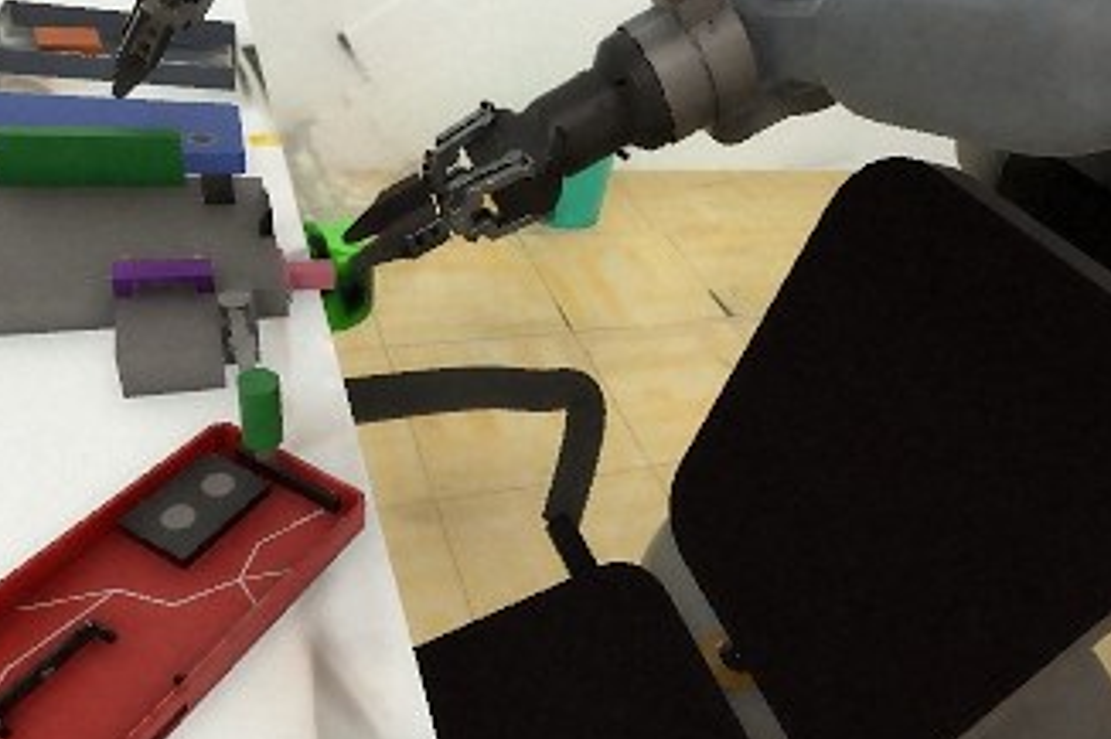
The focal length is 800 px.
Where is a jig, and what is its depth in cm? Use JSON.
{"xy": [86, 206], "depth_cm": 46.4}
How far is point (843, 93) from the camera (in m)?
0.41
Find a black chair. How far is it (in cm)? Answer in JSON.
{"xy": [840, 485], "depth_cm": 63.1}
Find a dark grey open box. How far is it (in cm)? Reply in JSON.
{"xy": [18, 28], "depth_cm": 66.2}
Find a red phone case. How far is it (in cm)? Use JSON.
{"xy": [127, 628], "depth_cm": 30.0}
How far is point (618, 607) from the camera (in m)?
0.77
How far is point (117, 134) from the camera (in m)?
0.47
